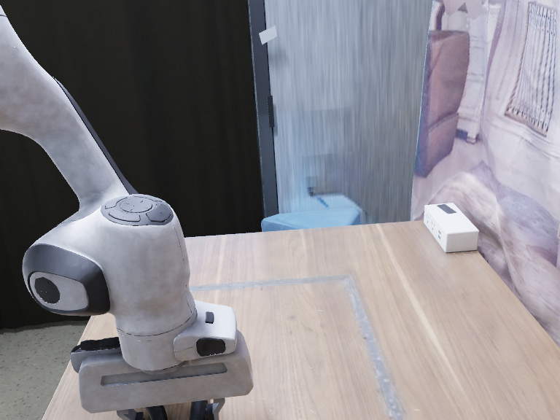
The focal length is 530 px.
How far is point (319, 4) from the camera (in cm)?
204.9
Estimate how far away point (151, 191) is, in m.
2.168
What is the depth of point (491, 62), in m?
0.978
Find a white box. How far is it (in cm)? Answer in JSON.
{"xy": [443, 220], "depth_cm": 107.2}
